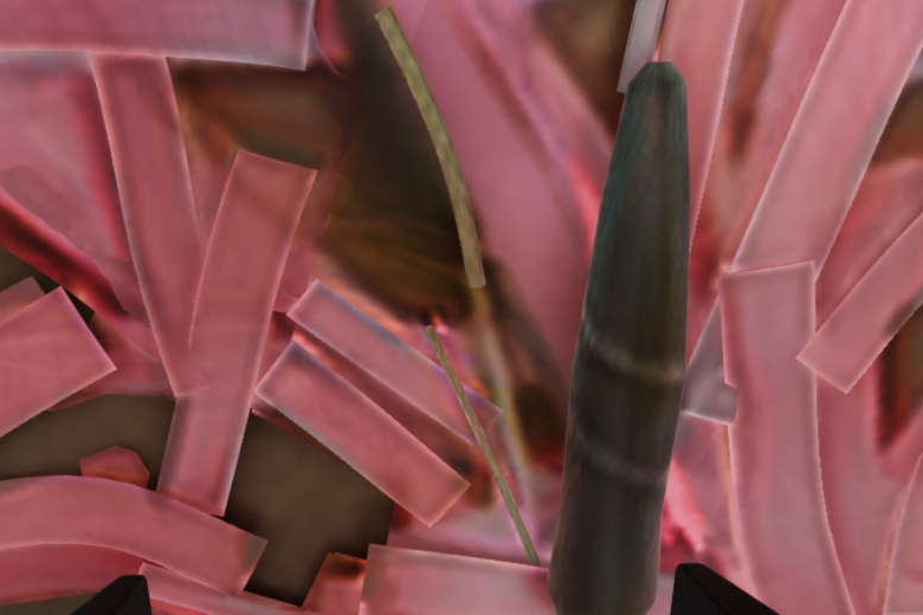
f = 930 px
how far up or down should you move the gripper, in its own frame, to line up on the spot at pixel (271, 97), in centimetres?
Up by 4.6 cm.
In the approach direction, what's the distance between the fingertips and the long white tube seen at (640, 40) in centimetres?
Roughly 6.6 cm.
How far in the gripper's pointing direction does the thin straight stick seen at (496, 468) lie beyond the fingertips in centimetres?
Roughly 6.0 cm.
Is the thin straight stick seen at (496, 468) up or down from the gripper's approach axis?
Down.
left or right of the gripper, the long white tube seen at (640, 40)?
Right.
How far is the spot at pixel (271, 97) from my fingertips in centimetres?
Roughly 8.9 cm.
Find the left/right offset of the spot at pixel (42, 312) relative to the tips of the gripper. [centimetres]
Left by 6.5 cm.
